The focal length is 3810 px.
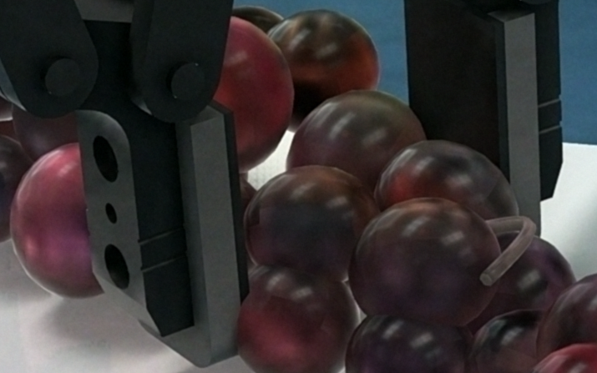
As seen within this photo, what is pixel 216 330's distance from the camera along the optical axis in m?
0.505

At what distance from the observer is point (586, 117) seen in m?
0.634

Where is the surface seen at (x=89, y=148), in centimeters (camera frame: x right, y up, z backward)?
(-2.8, 0.5, -50.2)

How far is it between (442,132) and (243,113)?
29 mm

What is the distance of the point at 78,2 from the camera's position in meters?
0.490

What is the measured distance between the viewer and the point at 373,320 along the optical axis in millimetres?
495

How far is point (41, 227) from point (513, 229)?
7.0cm

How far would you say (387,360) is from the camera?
49.1 cm

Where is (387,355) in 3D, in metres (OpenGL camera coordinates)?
(0.011, -0.022, -0.491)

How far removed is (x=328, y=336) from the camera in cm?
50.5

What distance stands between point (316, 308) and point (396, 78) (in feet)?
0.499

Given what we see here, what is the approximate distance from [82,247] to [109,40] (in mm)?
52

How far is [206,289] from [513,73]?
0.175 feet

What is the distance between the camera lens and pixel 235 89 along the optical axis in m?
0.524

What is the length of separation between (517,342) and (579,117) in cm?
15.0

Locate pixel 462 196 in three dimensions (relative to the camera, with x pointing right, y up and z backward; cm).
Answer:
(2.2, -0.1, -51.4)

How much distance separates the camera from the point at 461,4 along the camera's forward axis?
1.709ft

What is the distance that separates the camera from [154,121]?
1.616 ft
